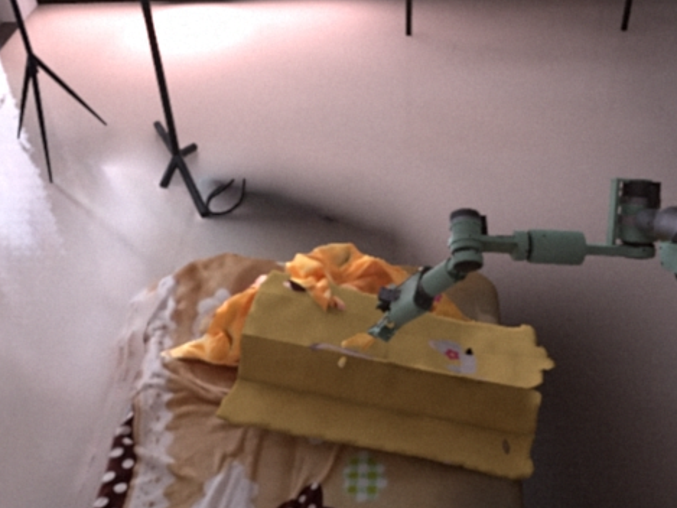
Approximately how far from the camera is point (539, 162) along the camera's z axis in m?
3.188

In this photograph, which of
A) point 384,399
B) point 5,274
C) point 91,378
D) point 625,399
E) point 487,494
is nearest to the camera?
point 487,494

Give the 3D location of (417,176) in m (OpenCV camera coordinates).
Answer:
(0.316, -0.309, 3.155)

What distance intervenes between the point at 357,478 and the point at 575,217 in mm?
1528

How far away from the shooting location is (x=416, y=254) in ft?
9.149

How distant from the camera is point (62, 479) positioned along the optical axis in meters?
2.144

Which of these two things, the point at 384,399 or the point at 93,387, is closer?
the point at 384,399

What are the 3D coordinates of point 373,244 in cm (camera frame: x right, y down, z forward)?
(12.4, -3.5, 284.3)

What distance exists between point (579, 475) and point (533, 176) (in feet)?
4.456

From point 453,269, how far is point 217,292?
940 millimetres

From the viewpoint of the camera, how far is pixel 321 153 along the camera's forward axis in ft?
10.901

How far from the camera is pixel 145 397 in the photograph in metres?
1.944

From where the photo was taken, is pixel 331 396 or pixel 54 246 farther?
pixel 54 246

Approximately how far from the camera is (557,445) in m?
2.158

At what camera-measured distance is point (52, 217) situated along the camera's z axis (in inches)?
120.97

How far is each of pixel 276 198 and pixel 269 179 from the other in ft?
0.451

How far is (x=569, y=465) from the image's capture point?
6.918 feet

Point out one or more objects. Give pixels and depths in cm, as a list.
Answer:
- crumpled cloth (309, 282): 195.9 cm
- yellow cloth (298, 354): 184.4 cm
